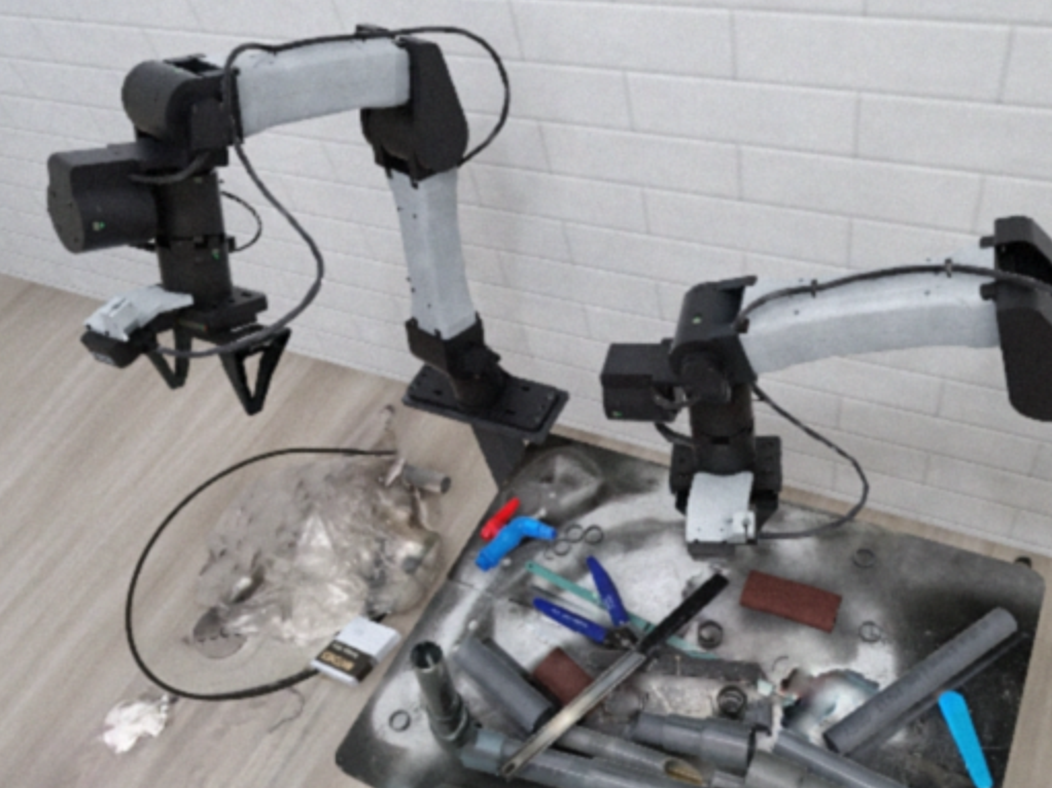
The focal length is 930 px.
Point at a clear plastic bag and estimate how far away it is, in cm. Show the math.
Pixel: (293, 546)
Edge pixels: (196, 588), (424, 512)
Apparent span = √((424 - 196)² + (588 - 512)²) = 240 px
Real span ≈ 37.1 cm
Depth = focal length · real span / apparent span = 930 · 37.1 / 240 = 143.8 cm
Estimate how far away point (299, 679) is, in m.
1.310
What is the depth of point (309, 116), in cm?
80.3
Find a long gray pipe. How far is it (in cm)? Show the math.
Pixel: (875, 712)
Edge pixels: (828, 746), (1012, 615)
Apparent span = √((1012 - 828)² + (746 - 615)²) = 226 px
Real span ≈ 21.9 cm
Depth = focal length · real span / apparent span = 930 · 21.9 / 226 = 90.1 cm
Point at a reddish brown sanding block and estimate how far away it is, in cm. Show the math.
Pixel: (558, 675)
Edge pixels: (543, 658), (580, 695)
Apparent span = √((580 - 543)² + (695 - 658)²) = 52 px
Real span ≈ 5.5 cm
Depth = focal length · real span / apparent span = 930 · 5.5 / 52 = 98.4 cm
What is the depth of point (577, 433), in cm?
149.3
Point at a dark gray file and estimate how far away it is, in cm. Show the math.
Pixel: (738, 669)
Edge pixels: (642, 662), (761, 673)
Apparent span = √((761 - 642)² + (673 - 662)²) = 120 px
Real span ≈ 11.8 cm
Depth = focal length · real span / apparent span = 930 · 11.8 / 120 = 91.5 cm
